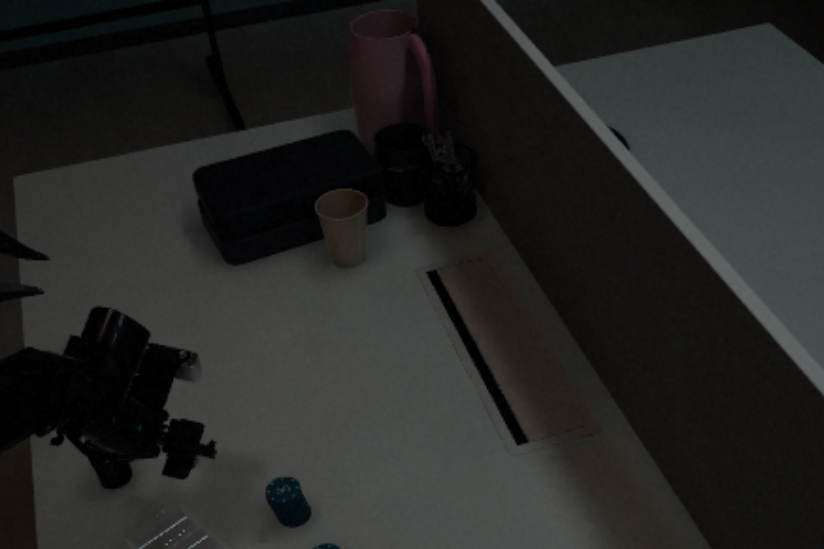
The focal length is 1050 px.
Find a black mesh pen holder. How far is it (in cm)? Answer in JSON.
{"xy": [432, 208], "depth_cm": 158.1}
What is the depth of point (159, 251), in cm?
158.1
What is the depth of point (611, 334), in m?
1.228
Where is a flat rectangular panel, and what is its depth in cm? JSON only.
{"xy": [487, 325], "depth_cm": 142.4}
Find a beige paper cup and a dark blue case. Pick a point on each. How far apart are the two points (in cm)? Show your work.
Beige paper cup: pixel (349, 242), depth ≈ 149.3 cm
Dark blue case: pixel (259, 244), depth ≈ 153.6 cm
Difference in the image plane ≈ 13.8 cm
Depth difference = 153.6 - 149.3 = 4.3 cm
Straight-line distance = sqrt(difference in the image plane^2 + depth difference^2) = sqrt(13.8^2 + 4.3^2) = 14.5 cm
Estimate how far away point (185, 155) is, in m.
1.777
